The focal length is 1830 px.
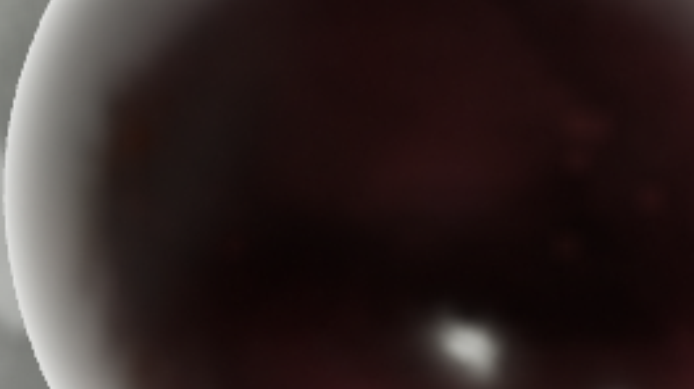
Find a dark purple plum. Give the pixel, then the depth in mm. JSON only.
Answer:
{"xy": [579, 243], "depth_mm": 84}

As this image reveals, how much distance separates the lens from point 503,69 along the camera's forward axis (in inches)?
3.34

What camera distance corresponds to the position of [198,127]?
0.09 metres

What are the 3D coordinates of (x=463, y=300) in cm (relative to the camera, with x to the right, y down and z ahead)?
(0.5, 0.5, 8.4)

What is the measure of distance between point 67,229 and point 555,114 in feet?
0.09

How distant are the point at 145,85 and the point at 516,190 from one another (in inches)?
0.77

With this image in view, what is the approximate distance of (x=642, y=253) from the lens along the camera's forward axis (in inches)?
3.33

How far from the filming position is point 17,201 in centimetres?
10.0

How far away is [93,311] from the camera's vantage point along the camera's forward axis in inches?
3.69

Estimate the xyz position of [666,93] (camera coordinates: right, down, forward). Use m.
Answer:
(0.015, -0.005, 0.086)

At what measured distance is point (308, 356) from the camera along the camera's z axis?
0.09 metres

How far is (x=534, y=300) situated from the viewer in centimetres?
8.4

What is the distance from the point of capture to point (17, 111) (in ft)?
0.34

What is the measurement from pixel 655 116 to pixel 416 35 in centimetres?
1.2

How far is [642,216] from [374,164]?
1.3 cm
